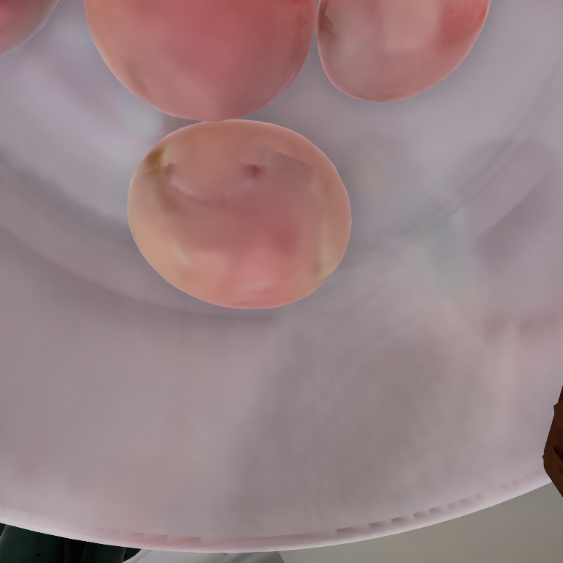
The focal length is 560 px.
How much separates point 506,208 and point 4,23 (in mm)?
114

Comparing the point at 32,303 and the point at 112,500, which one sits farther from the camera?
the point at 32,303

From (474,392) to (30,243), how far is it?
0.355 ft

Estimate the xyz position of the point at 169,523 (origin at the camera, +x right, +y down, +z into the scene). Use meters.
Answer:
(-0.021, 0.045, 0.105)

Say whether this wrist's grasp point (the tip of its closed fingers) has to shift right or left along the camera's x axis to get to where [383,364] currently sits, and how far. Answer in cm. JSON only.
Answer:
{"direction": "right", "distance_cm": 2.7}

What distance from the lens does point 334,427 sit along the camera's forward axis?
120 mm

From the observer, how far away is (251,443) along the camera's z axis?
0.119m

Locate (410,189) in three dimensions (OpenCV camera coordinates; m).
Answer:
(0.035, -0.025, 0.150)

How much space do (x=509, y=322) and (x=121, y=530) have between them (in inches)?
3.44

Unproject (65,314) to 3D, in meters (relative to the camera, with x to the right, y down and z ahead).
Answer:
(-0.050, 0.008, 0.131)

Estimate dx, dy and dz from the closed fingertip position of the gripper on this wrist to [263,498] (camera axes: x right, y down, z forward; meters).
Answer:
(0.000, 0.027, 0.045)

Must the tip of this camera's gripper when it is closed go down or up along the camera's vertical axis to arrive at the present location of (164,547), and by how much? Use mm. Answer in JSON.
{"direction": "down", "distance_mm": 33}

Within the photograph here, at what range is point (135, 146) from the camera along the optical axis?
0.142 m

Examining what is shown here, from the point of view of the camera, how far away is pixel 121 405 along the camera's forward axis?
0.120 meters

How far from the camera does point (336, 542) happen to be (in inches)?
4.10

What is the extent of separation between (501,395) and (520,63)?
0.260ft

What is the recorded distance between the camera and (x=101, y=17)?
0.322ft

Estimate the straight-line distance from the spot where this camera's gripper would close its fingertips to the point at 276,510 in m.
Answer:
0.052

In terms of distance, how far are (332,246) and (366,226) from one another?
0.132ft

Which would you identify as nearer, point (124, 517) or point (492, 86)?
point (124, 517)

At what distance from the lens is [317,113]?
13.9cm

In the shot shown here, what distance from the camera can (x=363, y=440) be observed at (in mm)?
116

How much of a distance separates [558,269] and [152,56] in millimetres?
90

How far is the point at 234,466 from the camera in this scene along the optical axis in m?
0.115

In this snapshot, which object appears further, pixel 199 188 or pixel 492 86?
pixel 492 86
